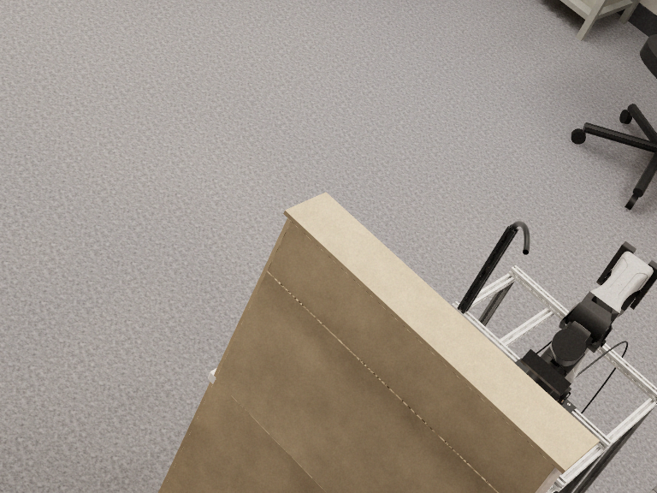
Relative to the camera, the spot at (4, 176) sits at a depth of 3.62 m.
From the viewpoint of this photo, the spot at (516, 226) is 2.71 m away.
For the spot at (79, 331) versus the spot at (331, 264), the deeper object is the spot at (79, 331).
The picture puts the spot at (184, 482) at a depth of 2.64 m.
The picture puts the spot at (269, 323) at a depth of 2.32 m.
